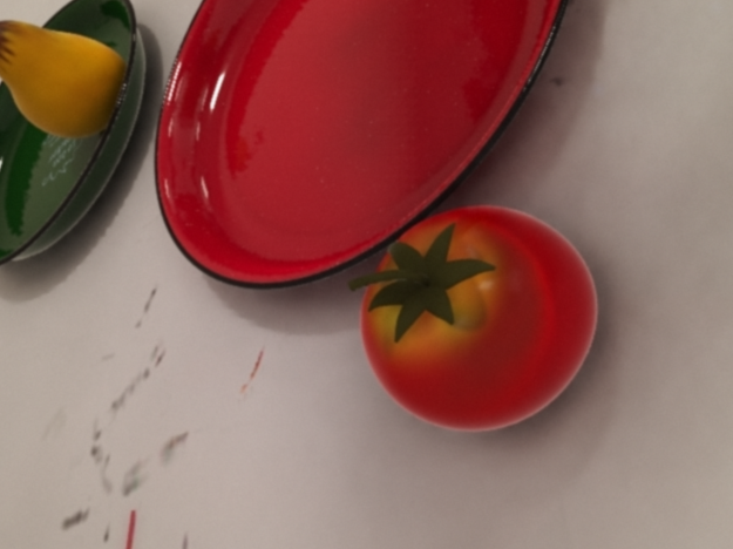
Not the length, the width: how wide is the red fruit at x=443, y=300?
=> 70 millimeters
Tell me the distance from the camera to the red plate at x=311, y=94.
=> 336 millimeters
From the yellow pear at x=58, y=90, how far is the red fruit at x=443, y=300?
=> 343 millimeters
